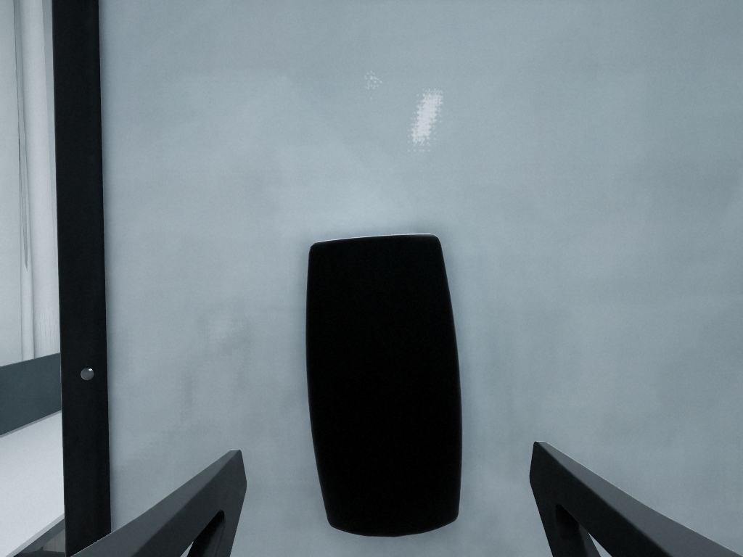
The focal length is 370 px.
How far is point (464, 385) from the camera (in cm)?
16.5
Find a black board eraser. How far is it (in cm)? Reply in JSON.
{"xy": [376, 374], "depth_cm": 11.9}
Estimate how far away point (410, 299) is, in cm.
12.3
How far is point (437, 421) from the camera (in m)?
0.121
